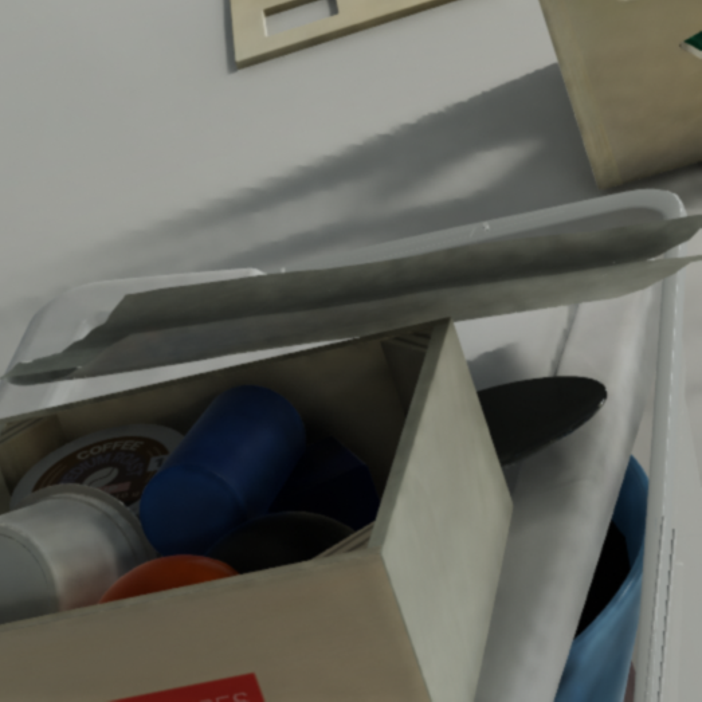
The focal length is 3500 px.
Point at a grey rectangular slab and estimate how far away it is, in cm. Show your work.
Location: (368, 286)
Opposite edges: (79, 340), (668, 250)
Span in pixels = √((668 − 79)² + (340 − 250)²) = 596 px
True span ≈ 16.7 cm
Depth = focal length × true span / span in pixels = 3500 × 16.7 / 596 = 98.1 cm
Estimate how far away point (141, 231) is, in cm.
147.0
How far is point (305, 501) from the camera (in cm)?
90.2
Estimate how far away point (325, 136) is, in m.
1.496
